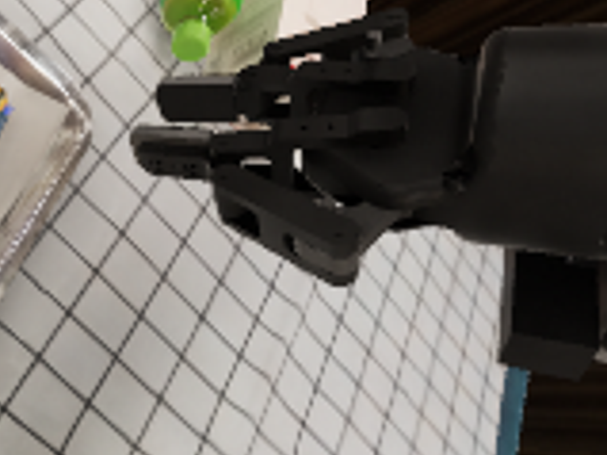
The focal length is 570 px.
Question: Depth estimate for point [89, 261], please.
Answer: 37.5 cm

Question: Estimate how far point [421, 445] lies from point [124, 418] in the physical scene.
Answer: 36.2 cm

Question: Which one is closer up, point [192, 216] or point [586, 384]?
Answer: point [192, 216]

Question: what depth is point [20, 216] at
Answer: 32.4 cm

